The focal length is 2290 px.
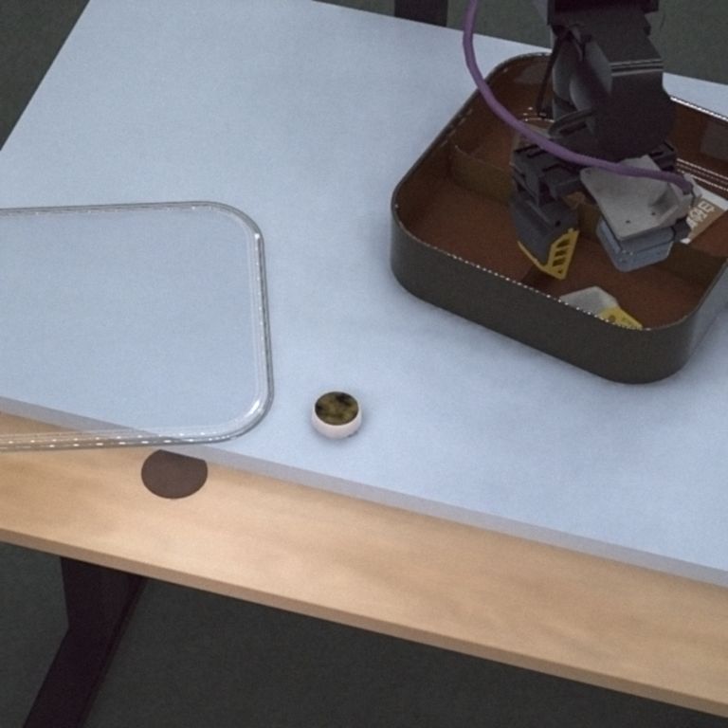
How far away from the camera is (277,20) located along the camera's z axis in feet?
6.595

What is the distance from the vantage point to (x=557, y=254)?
1663mm

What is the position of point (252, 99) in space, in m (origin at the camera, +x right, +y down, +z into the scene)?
(-0.094, -0.224, 1.941)

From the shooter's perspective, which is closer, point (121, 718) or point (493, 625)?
point (493, 625)

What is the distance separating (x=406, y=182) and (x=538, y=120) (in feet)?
0.618

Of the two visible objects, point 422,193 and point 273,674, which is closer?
point 422,193

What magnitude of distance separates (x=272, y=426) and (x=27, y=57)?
1.289 m

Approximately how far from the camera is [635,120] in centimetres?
152.0

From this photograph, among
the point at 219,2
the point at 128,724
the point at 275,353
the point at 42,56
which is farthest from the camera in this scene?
the point at 42,56

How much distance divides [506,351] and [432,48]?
1.169ft

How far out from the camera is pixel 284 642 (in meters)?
2.284

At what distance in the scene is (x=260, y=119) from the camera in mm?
1923

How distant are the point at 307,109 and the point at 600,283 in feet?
1.014

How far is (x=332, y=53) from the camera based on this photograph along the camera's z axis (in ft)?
6.503

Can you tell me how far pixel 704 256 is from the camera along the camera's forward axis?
1776mm

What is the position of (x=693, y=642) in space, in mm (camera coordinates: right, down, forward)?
(230, 195, 1602)

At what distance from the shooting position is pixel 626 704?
7.364 ft

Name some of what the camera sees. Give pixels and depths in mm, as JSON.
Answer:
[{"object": "short cylinder", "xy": [336, 422], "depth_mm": 1685}]
